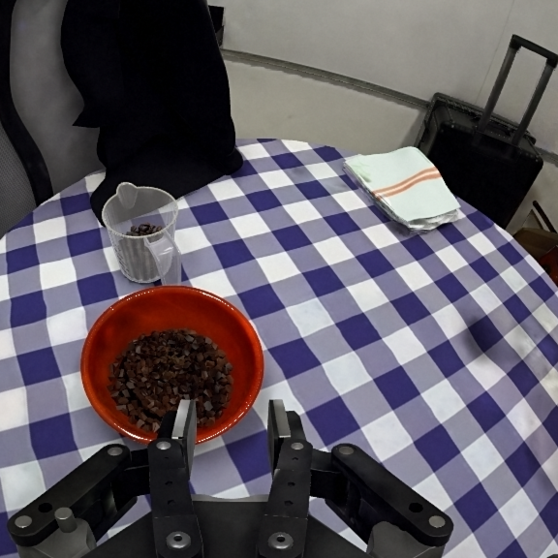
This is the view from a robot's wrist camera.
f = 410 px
the black suitcase depth value = 113.0 centimeters
the clear measuring cup near (140, 263) z-depth = 44.0 centimeters
the clear measuring cup near (140, 263) physical width = 7.0 centimeters
far object the red bowl near (208, 308) vs the dark brown chunks near (149, 411) = the red bowl
